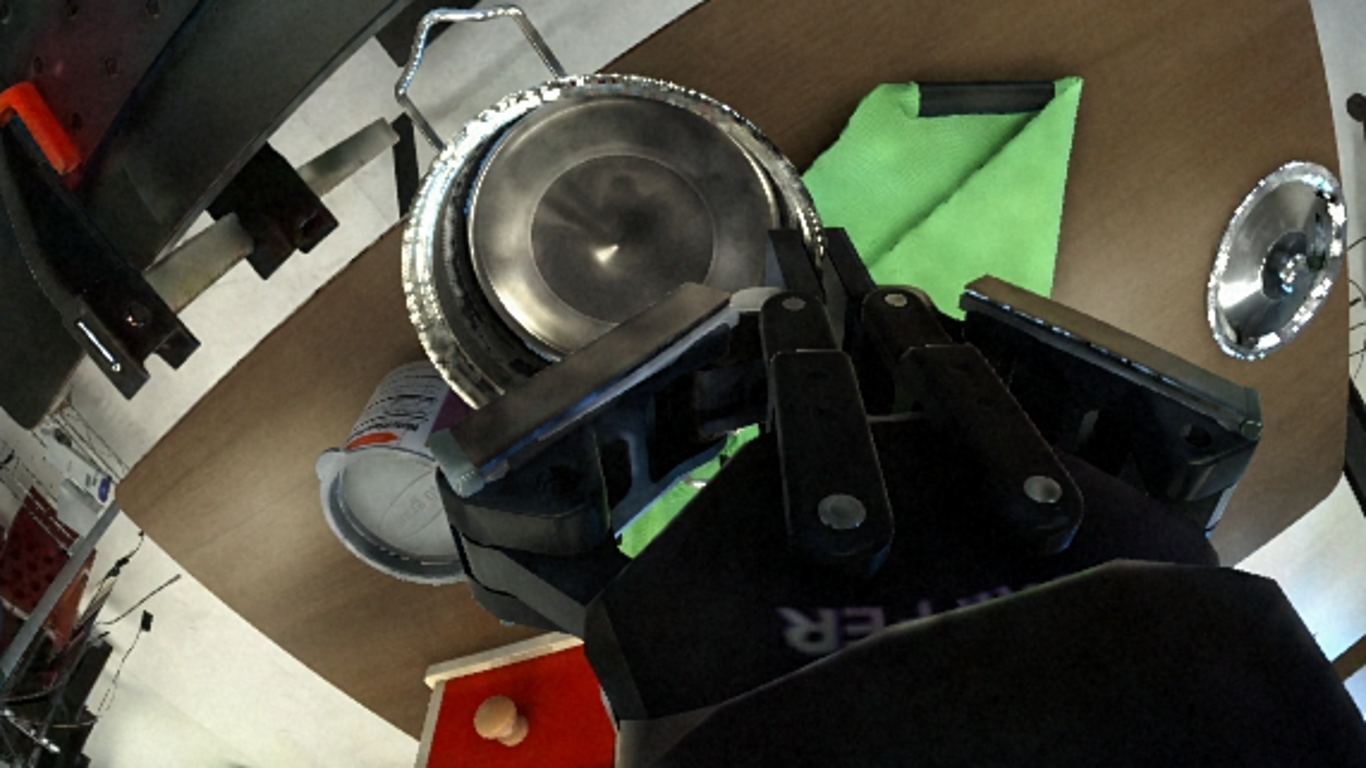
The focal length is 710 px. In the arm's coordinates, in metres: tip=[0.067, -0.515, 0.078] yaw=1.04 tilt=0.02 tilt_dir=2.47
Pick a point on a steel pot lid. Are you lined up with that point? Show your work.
Steel pot lid: at (1307, 211)
Spot straight below the gripper: (768, 182)
Offset right in the image ≈ 0.254 m
Offset up in the image ≈ -0.005 m
Image right, in the arm's axes = (cos(yaw), sin(yaw)) = (cos(1.04), sin(1.04)) = (0.506, 0.862)
Image up, in the arm's axes = (-sin(yaw), cos(yaw)) = (-0.862, 0.506)
Move = offset right * image right + offset up * image up = 0.254 * (0.506, 0.862) + (-0.005) * (-0.862, 0.506) = (0.133, 0.216) m
Target = tip + move = (0.067, -0.515) + (0.133, 0.216) = (0.200, -0.299) m
Length of the move = sqrt(0.133^2 + 0.216^2) = 0.254 m
Lined up (within 0.02 m)? 0.254 >= 0.02, so no
